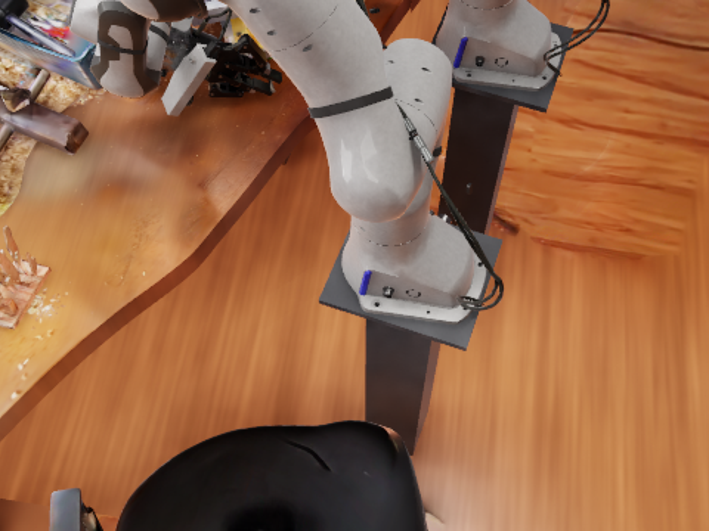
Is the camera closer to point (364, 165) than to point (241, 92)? Yes.
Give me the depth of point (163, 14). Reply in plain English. Close to 3.0 ft.
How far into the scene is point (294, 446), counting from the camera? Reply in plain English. Estimated at 5.0 ft.
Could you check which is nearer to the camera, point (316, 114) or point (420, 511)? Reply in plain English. Point (316, 114) is closer.
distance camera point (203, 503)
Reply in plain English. Roughly 4.8 ft.
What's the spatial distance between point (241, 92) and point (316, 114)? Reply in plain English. About 1.8 ft.
